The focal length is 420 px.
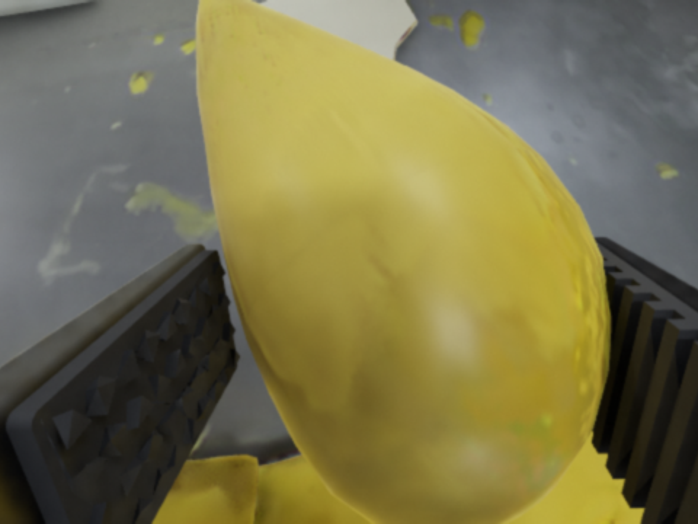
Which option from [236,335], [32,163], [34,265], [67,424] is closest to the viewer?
[67,424]

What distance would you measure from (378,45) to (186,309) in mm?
234

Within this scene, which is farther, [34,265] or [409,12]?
[409,12]

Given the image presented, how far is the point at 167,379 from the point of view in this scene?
5.2cm

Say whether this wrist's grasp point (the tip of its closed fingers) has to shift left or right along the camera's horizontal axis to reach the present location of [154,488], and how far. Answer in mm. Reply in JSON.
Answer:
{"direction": "left", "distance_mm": 30}

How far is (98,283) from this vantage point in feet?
0.695

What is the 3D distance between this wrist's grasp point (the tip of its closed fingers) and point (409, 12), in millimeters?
245

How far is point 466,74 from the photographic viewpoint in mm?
240

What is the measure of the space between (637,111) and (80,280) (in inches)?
12.03

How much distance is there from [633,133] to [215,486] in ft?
0.855

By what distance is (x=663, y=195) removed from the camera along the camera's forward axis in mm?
203

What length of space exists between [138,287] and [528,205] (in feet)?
0.156

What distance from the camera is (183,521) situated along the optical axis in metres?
0.144

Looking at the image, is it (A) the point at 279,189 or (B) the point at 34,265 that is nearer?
(A) the point at 279,189

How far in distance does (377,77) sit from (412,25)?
23.1cm

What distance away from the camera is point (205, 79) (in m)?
0.064

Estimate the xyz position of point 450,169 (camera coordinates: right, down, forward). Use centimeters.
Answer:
(1.1, -1.0, 4.5)

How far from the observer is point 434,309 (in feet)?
0.131

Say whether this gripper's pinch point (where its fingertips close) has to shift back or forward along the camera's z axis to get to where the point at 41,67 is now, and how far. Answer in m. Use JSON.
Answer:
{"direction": "forward", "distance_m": 0.193}

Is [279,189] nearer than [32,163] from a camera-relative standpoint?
Yes

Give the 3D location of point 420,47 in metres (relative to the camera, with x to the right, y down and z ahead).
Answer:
(0.044, -0.130, 0.250)

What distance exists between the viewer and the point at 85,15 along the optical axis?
0.909 feet

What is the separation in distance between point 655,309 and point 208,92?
6.4 cm

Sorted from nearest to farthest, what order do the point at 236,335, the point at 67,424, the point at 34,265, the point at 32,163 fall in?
1. the point at 67,424
2. the point at 236,335
3. the point at 34,265
4. the point at 32,163

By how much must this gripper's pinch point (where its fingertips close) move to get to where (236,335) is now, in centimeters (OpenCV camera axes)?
(-5.9, 2.6, 12.7)

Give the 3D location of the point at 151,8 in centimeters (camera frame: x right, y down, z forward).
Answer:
(-12.2, -15.9, 27.6)

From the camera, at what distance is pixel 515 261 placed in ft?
0.137
